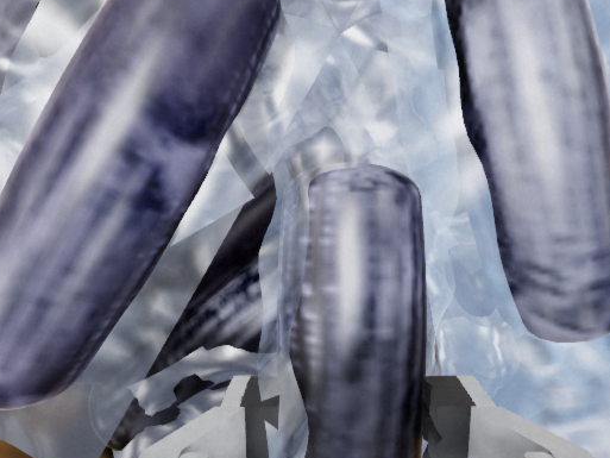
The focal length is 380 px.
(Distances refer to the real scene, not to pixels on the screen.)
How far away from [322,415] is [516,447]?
0.045 m

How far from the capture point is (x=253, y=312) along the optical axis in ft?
0.498

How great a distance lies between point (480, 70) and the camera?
0.349ft

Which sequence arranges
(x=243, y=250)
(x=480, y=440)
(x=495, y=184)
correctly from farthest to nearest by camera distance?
(x=243, y=250) → (x=495, y=184) → (x=480, y=440)

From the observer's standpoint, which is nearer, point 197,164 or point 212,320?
point 197,164

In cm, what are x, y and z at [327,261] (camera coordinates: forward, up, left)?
(9.8, -0.8, -0.6)

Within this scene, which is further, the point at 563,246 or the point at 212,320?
the point at 212,320

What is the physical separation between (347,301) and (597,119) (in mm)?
84

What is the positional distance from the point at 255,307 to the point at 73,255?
68 mm

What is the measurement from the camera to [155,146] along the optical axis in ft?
0.341

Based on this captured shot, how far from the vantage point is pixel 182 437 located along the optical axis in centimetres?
8.4

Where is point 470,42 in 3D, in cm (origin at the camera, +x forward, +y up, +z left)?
(10.7, 5.3, -4.7)

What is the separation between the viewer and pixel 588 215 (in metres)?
0.102

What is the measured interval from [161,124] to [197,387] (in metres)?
0.107

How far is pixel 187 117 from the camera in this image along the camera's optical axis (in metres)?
0.106

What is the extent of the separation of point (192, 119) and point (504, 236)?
98mm

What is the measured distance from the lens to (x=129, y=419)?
0.522 feet

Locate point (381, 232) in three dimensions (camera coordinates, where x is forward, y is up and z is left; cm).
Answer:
(9.8, -0.1, -2.0)

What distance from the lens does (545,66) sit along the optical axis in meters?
0.098

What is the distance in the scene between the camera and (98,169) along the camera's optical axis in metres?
0.101

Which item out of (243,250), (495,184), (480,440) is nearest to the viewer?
(480,440)

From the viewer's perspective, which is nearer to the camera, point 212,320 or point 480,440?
point 480,440

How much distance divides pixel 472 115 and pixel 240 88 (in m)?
0.070
